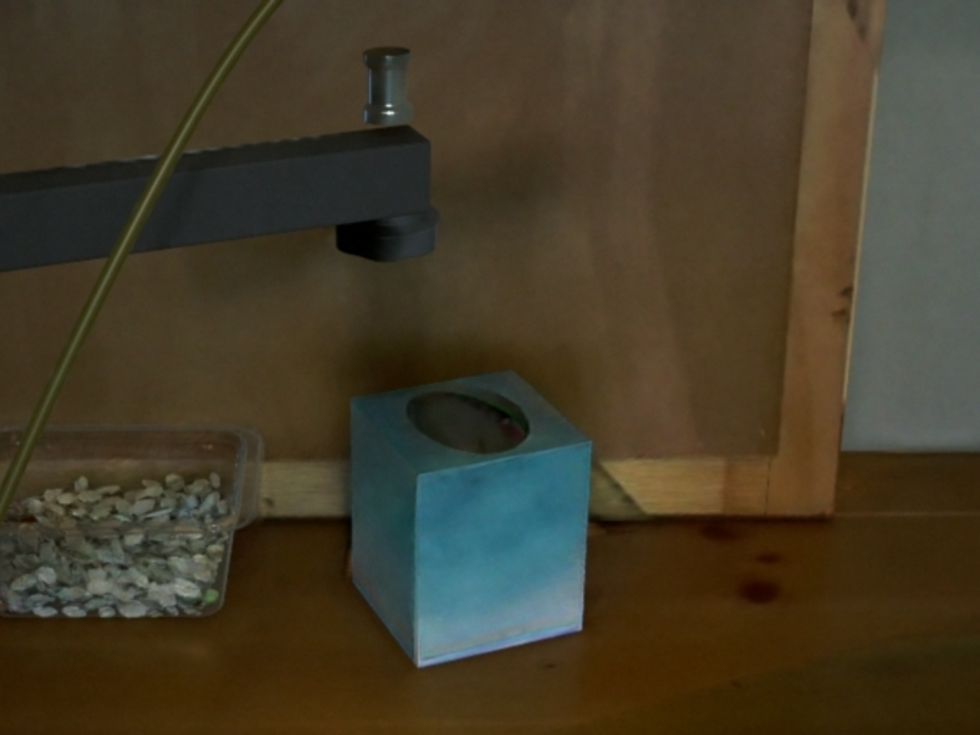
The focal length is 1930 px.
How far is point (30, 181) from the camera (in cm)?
57.0
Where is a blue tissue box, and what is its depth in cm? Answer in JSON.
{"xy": [484, 499], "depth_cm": 111.3}
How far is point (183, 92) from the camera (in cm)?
117.9
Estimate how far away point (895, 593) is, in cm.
122.6
